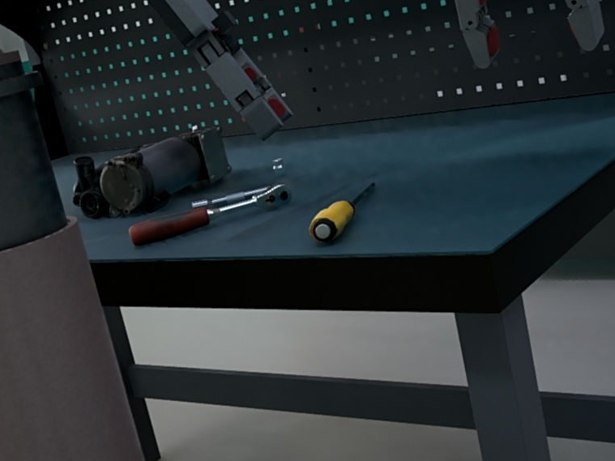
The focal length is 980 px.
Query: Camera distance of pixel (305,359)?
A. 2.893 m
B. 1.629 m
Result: A.
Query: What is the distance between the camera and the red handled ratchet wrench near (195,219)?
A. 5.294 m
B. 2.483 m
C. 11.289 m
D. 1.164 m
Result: D.
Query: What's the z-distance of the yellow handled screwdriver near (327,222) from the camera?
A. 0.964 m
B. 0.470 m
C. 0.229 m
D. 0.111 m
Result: A.
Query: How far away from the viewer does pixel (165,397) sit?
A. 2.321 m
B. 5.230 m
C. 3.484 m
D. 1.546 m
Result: A.
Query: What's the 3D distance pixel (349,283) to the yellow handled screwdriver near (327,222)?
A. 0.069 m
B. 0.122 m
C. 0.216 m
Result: A.
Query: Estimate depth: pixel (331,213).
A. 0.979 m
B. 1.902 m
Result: A.
